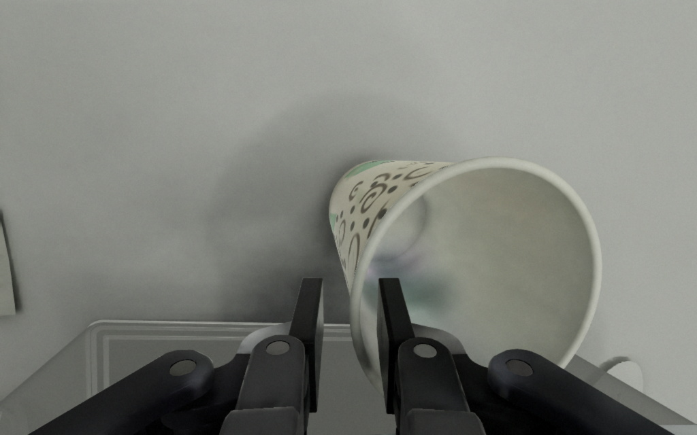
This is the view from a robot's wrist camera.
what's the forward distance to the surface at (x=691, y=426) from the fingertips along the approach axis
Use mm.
13 millimetres.
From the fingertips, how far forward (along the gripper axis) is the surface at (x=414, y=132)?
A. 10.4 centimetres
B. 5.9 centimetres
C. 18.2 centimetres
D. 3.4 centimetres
A.
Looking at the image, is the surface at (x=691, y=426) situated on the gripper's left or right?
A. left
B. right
B.
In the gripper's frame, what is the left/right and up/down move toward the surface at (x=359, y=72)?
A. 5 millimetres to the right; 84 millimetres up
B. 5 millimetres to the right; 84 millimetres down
A.
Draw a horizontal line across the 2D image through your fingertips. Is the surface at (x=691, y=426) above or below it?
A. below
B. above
A.
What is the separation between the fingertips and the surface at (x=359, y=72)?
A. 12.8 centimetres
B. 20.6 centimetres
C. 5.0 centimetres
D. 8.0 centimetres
A.
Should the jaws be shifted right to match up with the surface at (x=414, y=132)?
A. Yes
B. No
A.
